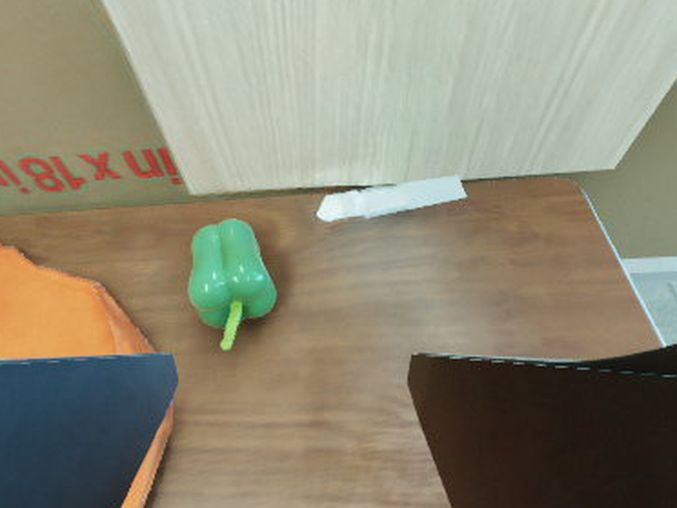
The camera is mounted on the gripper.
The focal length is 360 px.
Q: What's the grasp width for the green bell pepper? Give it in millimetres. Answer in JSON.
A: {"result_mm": 42}
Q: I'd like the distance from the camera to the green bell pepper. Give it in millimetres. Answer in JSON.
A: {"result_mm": 190}
